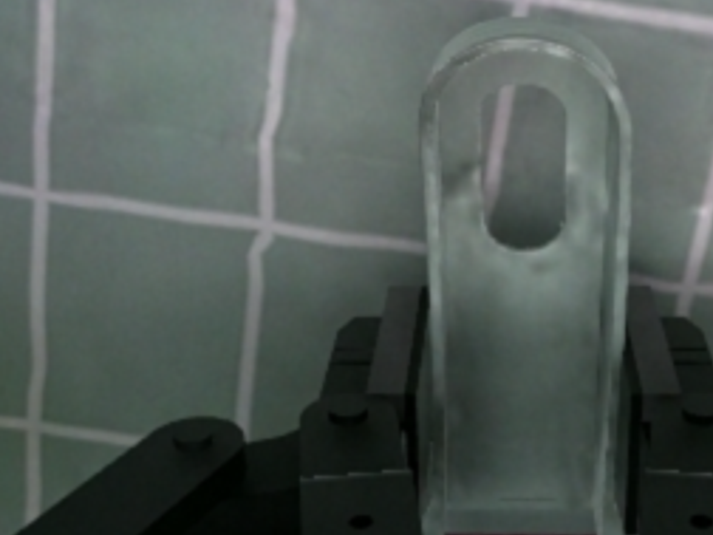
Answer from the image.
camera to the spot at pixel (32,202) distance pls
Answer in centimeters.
23.9 cm
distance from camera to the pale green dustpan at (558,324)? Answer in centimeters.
19.2 cm
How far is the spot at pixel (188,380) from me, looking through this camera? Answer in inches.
9.9 in
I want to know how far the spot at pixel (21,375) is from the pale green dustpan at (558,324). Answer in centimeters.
11.1 cm
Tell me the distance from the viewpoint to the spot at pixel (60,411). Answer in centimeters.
25.6 cm
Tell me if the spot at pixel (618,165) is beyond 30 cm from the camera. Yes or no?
No
